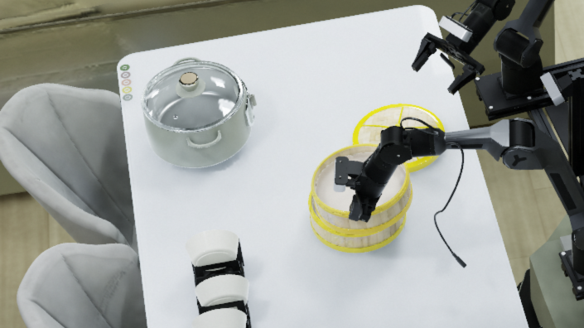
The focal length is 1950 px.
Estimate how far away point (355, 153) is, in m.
4.263
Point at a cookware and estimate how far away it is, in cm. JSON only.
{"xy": [215, 98], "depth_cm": 439.5}
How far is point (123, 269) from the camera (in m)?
4.275
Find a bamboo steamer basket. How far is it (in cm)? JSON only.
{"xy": [334, 217], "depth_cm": 413.1}
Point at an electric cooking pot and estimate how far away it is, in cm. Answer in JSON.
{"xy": [174, 143], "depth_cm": 438.5}
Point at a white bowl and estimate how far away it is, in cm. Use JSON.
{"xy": [224, 294], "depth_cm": 404.8}
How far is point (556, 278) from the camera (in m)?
4.733
